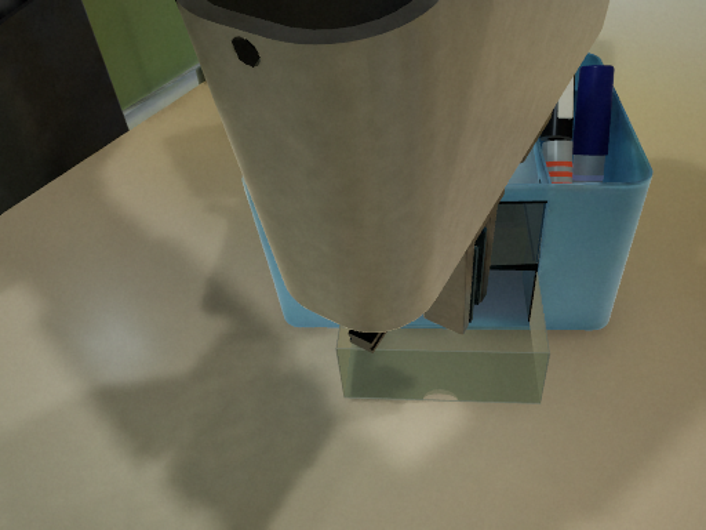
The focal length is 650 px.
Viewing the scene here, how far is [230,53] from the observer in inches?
4.03

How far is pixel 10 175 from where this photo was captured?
0.565 metres

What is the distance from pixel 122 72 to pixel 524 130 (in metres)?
1.661

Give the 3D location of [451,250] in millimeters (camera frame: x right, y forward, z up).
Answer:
(24, 160, 4)

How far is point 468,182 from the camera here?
0.489 feet

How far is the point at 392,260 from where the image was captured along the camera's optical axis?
0.452 feet

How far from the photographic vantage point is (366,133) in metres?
0.107

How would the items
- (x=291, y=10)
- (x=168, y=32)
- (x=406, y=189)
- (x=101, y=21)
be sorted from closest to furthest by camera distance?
1. (x=291, y=10)
2. (x=406, y=189)
3. (x=101, y=21)
4. (x=168, y=32)

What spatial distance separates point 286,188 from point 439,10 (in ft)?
0.148

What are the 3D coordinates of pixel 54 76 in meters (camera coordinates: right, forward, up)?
(-0.254, 0.550, 0.160)

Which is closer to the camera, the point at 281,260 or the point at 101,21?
the point at 281,260

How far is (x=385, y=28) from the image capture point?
0.306 ft

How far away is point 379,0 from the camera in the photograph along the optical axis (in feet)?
0.320

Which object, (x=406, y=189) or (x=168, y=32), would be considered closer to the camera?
(x=406, y=189)

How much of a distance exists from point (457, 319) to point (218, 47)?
0.188 meters

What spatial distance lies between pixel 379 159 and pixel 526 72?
6.4cm

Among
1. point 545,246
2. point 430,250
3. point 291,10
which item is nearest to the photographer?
point 291,10

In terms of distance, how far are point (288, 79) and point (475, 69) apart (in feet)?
0.134

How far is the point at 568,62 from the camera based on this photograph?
19.6cm

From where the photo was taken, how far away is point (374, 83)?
9.9 cm

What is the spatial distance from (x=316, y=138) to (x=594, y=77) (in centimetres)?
28.6

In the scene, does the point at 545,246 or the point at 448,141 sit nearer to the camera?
the point at 448,141

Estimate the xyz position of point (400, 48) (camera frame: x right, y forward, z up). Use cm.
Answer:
(0.7, 9.6, 3.2)
